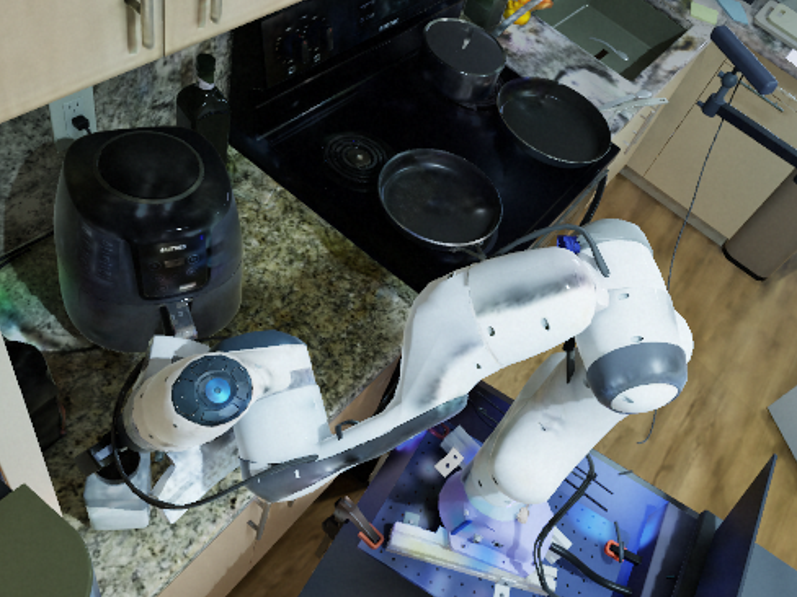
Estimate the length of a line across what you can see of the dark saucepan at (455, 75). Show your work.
True size ~ 20.0 cm
Edges: (416, 62), (492, 89)
Size in the image = sqrt((492 - 416)**2 + (89 - 62)**2) = 81 px
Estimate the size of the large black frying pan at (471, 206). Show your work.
True size ~ 27.6 cm
Edges: (377, 179), (501, 220)
Size in the image = sqrt((501 - 377)**2 + (220 - 179)**2) = 131 px
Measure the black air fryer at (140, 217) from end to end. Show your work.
True size ~ 26.9 cm
Edges: (54, 239), (233, 194)
Size in the image = sqrt((233 - 54)**2 + (239 - 194)**2) = 185 px
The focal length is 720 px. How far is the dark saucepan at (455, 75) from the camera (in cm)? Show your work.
Depth = focal length * true size / size in the image = 720 * 20.0 / 81 = 177.8 cm
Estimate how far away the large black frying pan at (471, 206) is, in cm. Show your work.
Depth = focal length * true size / size in the image = 720 * 27.6 / 131 = 151.7 cm
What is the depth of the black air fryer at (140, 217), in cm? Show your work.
Depth = focal length * true size / size in the image = 720 * 26.9 / 185 = 104.7 cm
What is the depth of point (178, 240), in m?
1.017
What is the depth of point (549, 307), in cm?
68.5
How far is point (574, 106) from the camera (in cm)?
194.3
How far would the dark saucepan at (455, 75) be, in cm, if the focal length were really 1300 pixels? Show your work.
Depth = focal length * true size / size in the image = 1300 * 20.0 / 81 = 321.0 cm
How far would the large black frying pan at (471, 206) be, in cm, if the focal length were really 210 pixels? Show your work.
Depth = focal length * true size / size in the image = 210 * 27.6 / 131 = 44.2 cm
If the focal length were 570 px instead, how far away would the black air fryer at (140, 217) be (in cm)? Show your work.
Depth = focal length * true size / size in the image = 570 * 26.9 / 185 = 82.9 cm
